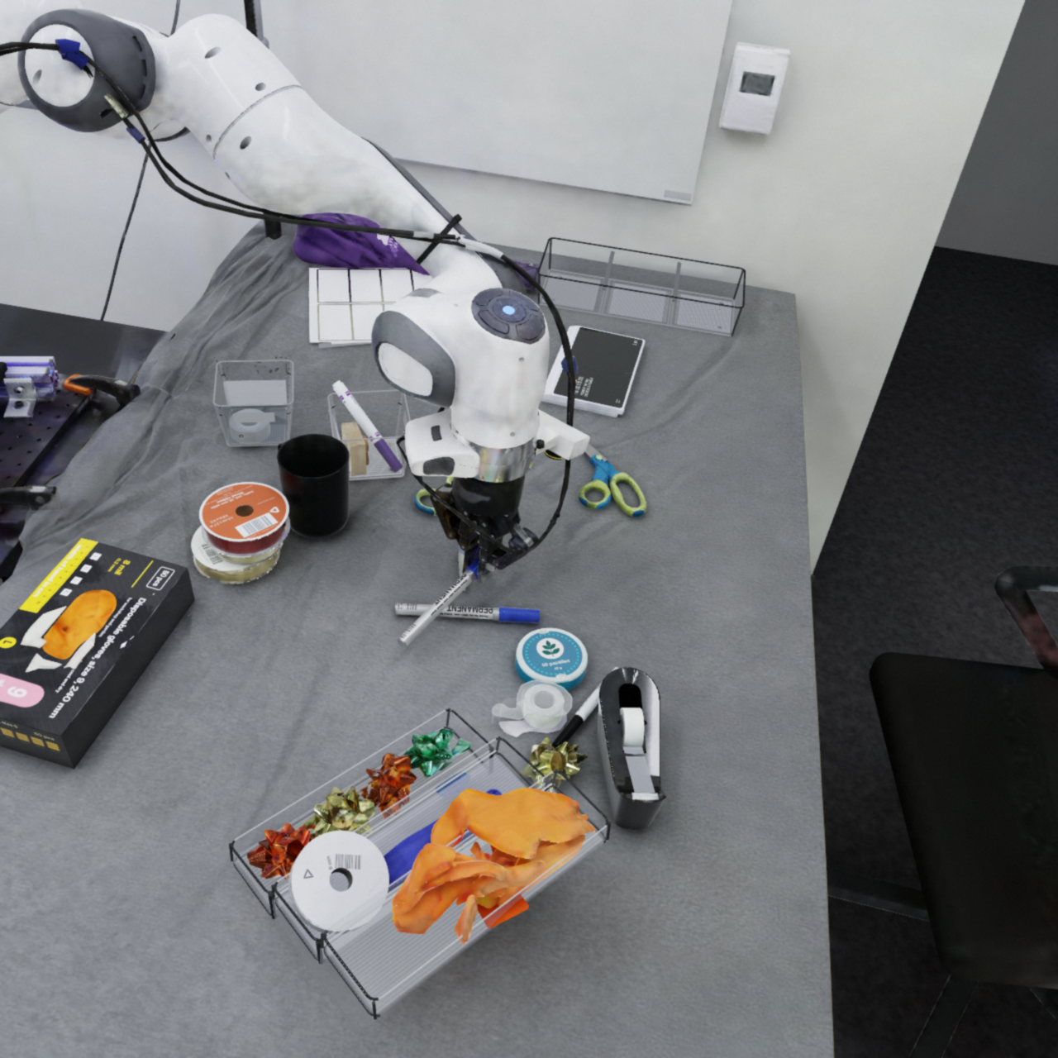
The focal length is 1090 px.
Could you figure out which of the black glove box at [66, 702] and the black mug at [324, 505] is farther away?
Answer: Farther: the black mug
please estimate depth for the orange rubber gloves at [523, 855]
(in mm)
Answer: Depth: 872mm.
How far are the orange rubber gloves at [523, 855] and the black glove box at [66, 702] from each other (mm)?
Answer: Best guess: 485mm.
